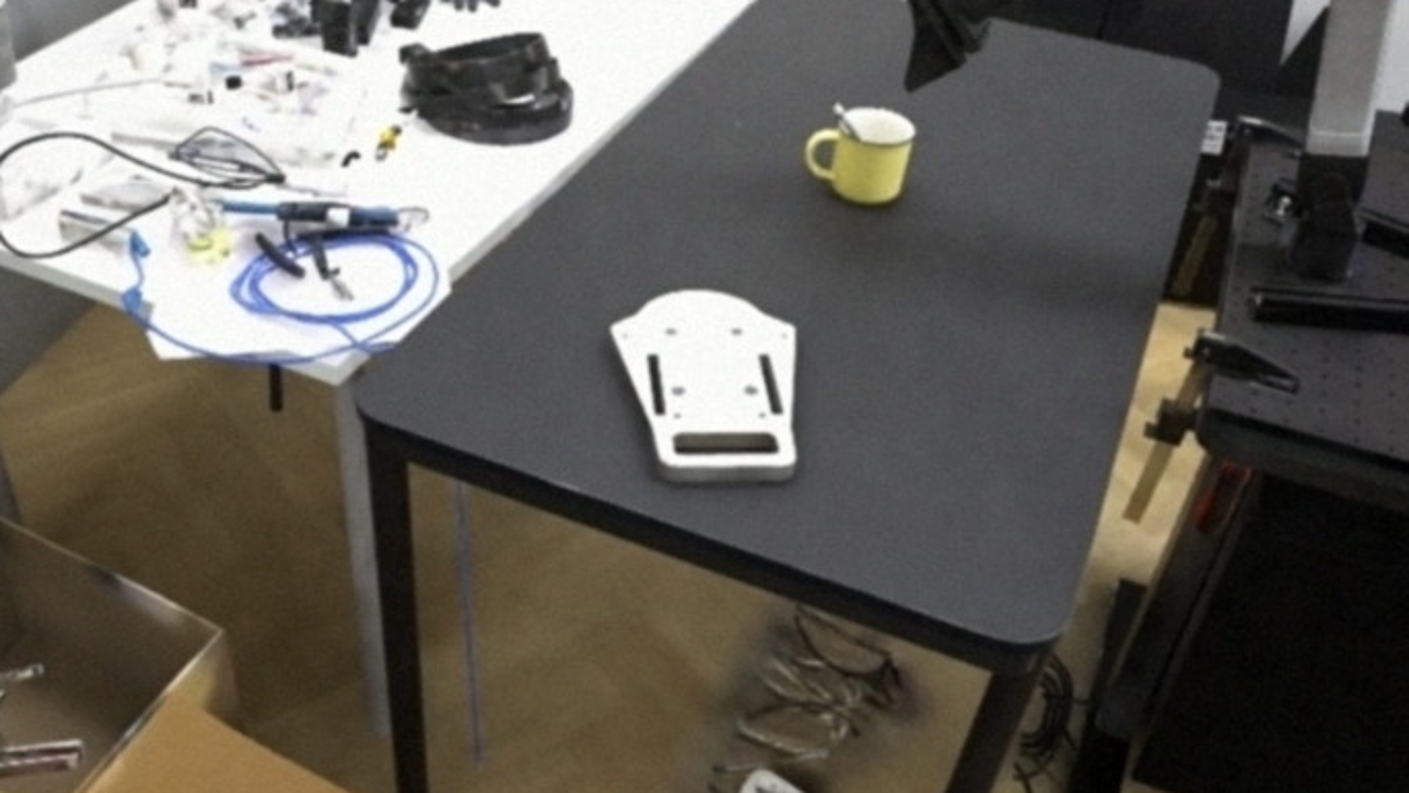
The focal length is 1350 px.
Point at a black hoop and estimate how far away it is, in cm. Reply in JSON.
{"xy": [427, 71], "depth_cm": 174.2}
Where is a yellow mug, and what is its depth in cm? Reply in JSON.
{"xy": [853, 169], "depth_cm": 161.4}
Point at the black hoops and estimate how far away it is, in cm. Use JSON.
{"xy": [497, 139], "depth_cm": 174.8}
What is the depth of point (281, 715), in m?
1.915
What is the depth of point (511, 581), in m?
2.140
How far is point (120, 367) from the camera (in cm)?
251.3
